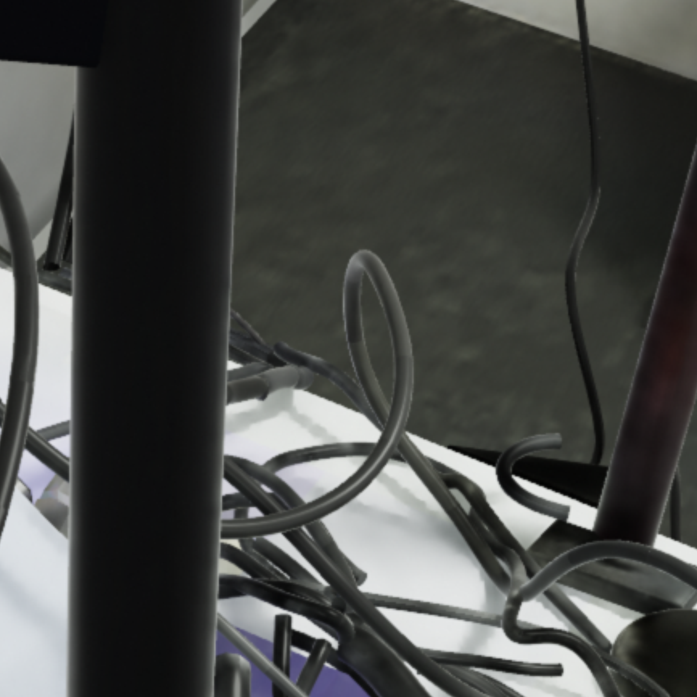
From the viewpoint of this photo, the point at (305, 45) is 3.2 metres away.
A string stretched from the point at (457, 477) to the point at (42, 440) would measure 0.3 metres.
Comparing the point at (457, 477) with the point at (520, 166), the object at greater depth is the point at (520, 166).
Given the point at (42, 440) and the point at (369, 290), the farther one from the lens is the point at (369, 290).
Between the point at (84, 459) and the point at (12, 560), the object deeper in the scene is the point at (12, 560).
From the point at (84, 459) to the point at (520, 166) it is 2.5 metres.
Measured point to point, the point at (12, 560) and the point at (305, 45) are 2.1 metres apart.
